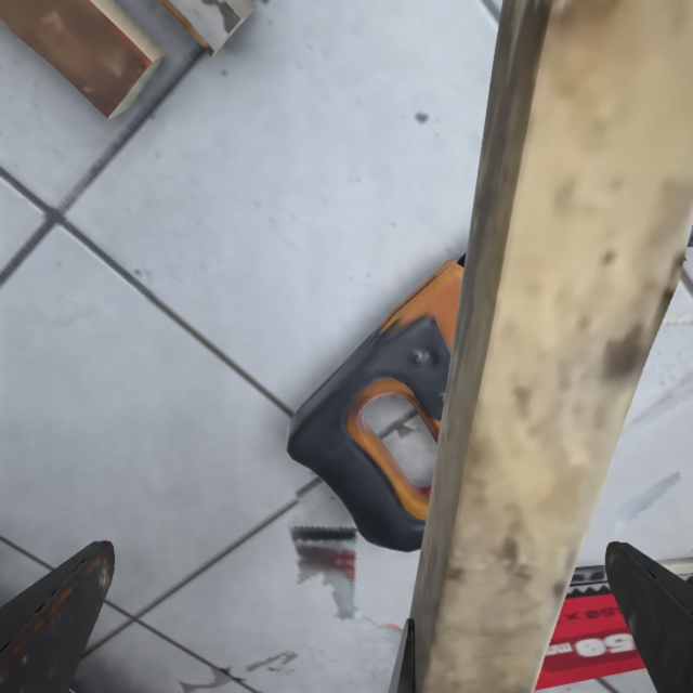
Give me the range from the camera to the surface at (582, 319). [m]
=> Around 0.109 m.
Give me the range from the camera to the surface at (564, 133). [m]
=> Around 0.092 m.
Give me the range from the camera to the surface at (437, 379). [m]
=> Around 0.310 m.
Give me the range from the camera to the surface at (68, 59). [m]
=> Around 0.241 m.
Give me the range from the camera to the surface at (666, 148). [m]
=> Around 0.094 m.
